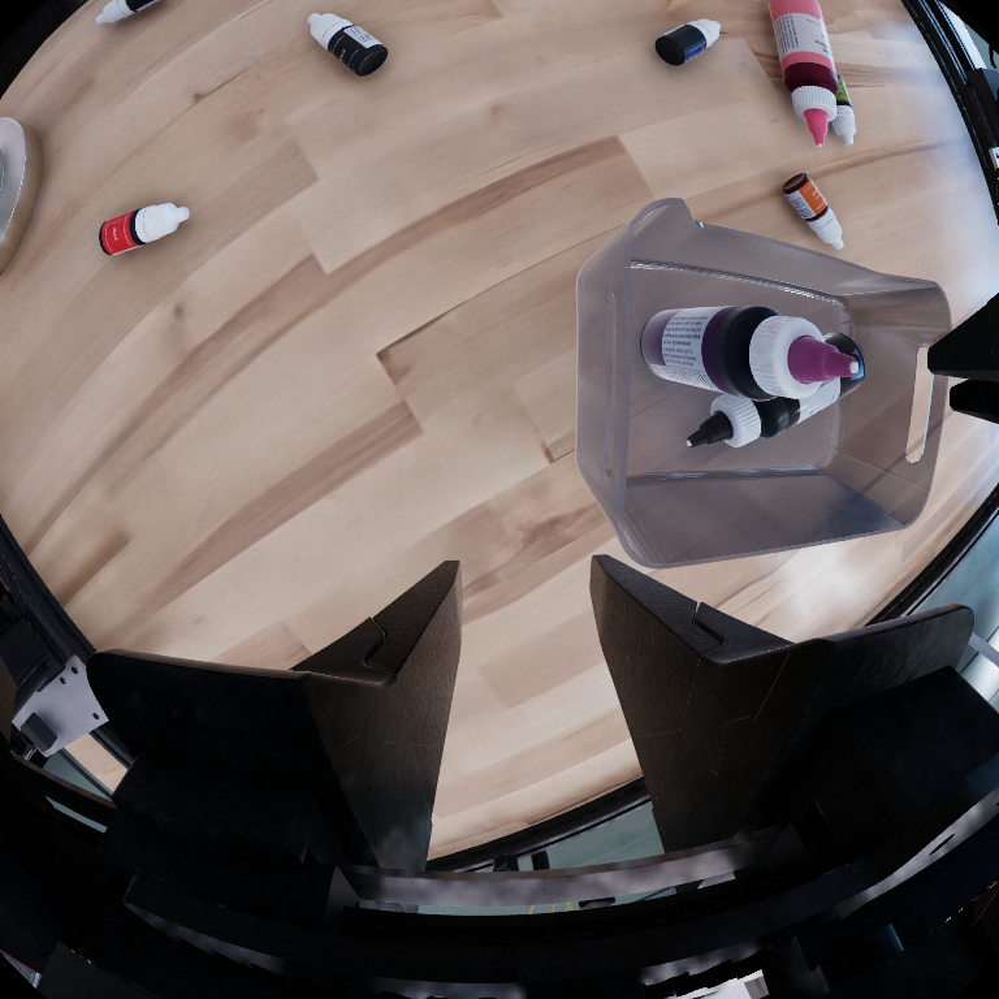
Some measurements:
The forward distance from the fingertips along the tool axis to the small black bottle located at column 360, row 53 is 9.6 cm.
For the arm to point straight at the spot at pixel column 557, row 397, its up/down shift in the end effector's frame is 2.7 cm up.
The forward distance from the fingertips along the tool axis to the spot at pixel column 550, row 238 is 12.5 cm.
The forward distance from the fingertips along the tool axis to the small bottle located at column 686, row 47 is 11.4 cm.
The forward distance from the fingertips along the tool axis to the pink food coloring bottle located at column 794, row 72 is 12.0 cm.
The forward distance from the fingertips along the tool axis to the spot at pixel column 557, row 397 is 12.5 cm.
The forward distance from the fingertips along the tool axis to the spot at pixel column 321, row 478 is 11.2 cm.
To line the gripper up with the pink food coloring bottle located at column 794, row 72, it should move 16.4 cm right and 23.5 cm up.
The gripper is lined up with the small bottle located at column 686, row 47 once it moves 9.0 cm right and 22.2 cm up.
